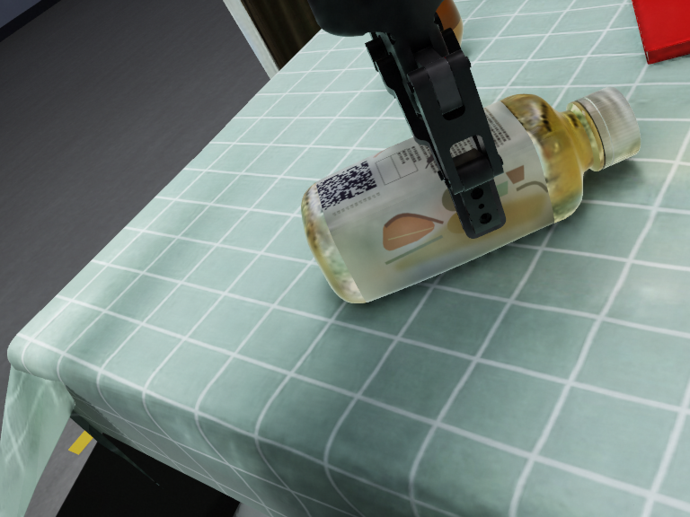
**Question:** Pick the farther one: the surface at 189,461 or the surface at 350,1.
**Answer:** Farther: the surface at 189,461

**Question:** Could you estimate how far the surface at 544,464 is from the camera?
**Answer:** The surface at 544,464 sits about 269mm away.

**Question:** The surface at 552,213 — depth?
**Answer:** 362mm from the camera.

**Question:** How much further from the lens than the surface at 287,348 is the surface at 259,56?
**Answer:** I'd say 654mm.

